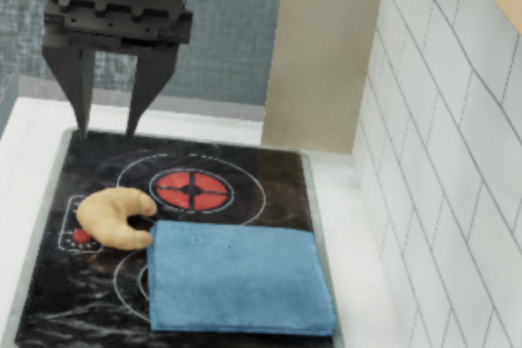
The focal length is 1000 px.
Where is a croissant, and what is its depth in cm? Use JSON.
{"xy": [109, 223], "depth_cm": 64.1}
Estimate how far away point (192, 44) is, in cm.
90.7
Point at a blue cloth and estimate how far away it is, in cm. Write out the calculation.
Pixel: (273, 291)
Endpoints: (148, 274), (326, 281)
Span in pixels = √((326 − 148)² + (281 − 274)²) = 178 px
True span ≈ 11.1 cm
Depth = focal length × true span / span in pixels = 1000 × 11.1 / 178 = 62.4 cm
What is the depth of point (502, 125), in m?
0.46
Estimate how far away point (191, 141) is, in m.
0.79
